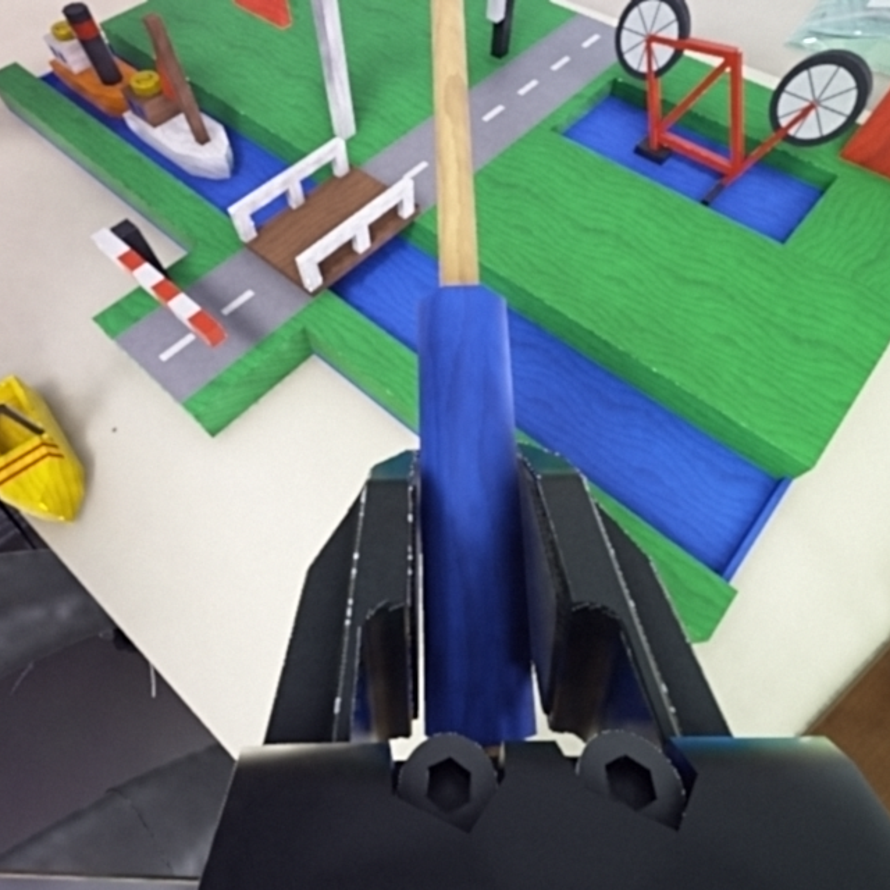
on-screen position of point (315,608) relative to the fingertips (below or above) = Below
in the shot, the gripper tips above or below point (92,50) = Below
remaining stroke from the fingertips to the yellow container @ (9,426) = 14 cm
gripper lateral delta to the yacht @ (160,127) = 19 cm left
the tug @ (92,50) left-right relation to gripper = Left
